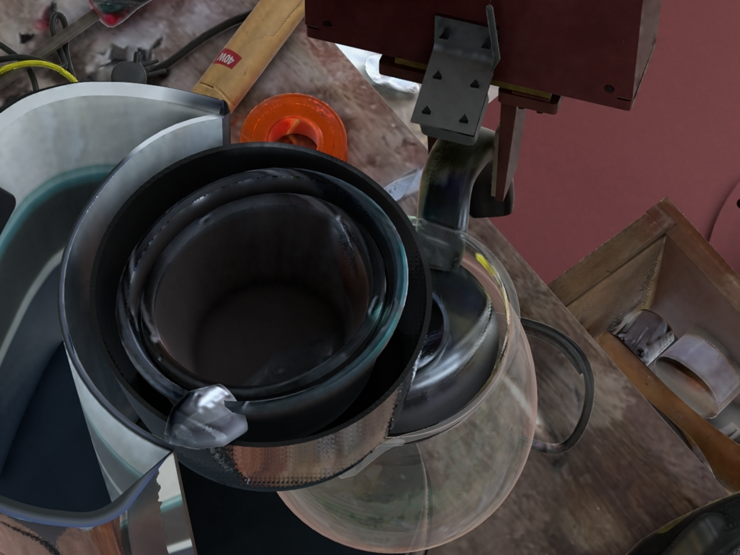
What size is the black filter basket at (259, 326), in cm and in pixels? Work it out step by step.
Actual span: about 11.2 cm
Edge pixels: (134, 366), (402, 244)
Span in pixels = sqrt((402 - 134)^2 + (366 - 244)^2) = 294 px
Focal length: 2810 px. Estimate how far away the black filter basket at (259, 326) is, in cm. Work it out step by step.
Distance = focal length * actual span / span in pixels = 2810 * 11.2 / 294 = 107.0 cm
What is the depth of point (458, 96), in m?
1.15
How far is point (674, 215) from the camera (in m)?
1.40
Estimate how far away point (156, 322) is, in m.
1.07
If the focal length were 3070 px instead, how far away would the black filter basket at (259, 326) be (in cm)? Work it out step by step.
Distance = focal length * actual span / span in pixels = 3070 * 11.2 / 294 = 117.0 cm
